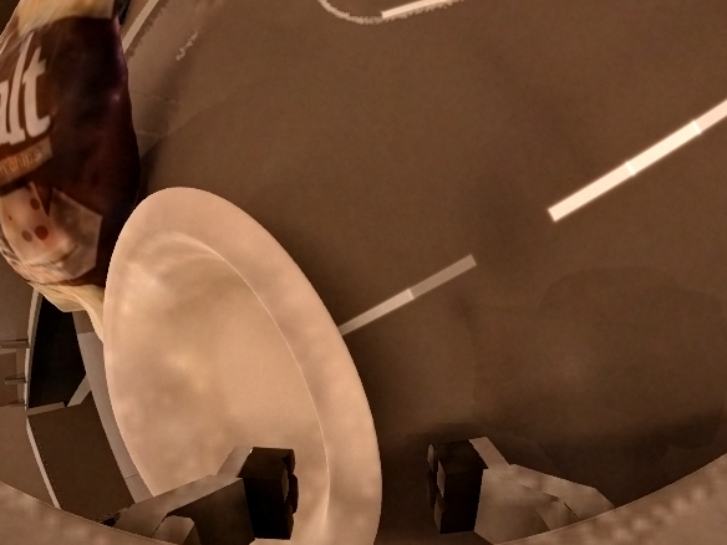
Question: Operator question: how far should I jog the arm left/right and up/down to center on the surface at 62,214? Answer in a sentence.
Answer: Move 6.4 inches left and 3.2 inches up to align with the surface at 62,214.

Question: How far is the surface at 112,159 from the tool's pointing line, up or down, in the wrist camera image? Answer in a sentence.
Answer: It's 4.4 inches up.

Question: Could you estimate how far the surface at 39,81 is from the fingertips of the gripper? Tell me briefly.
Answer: About 8.2 inches from the surface at 39,81.

